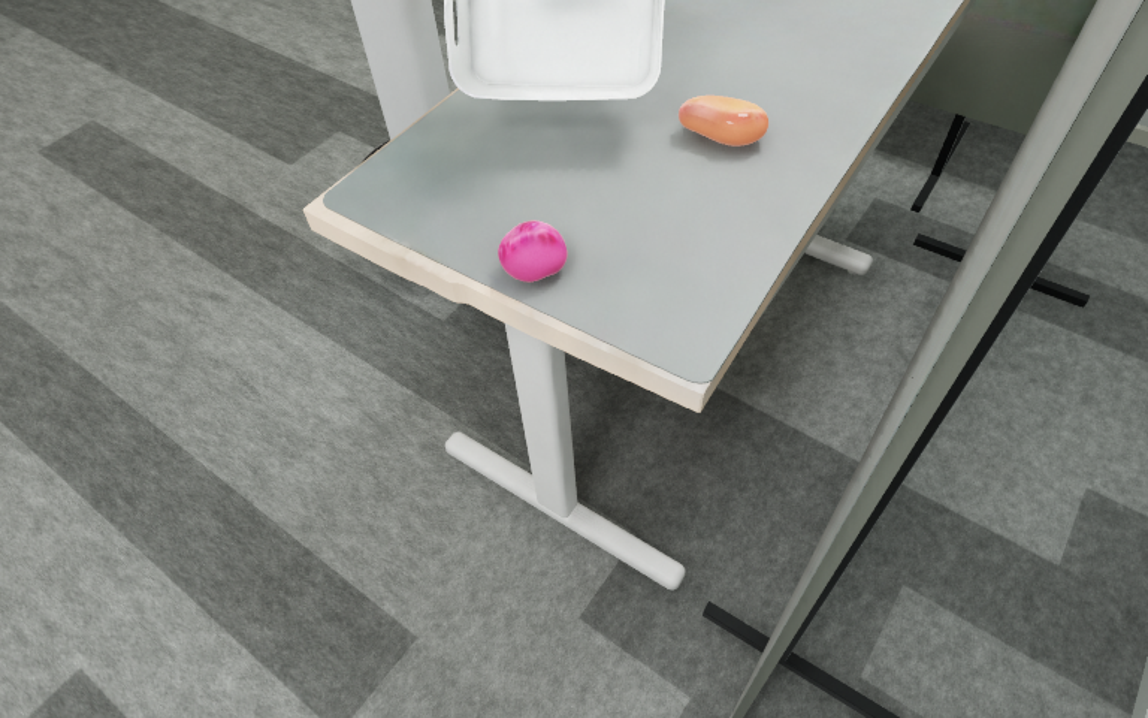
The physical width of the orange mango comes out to 6.2 cm.
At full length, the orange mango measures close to 12.5 cm.
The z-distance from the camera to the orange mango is 102.4 cm.
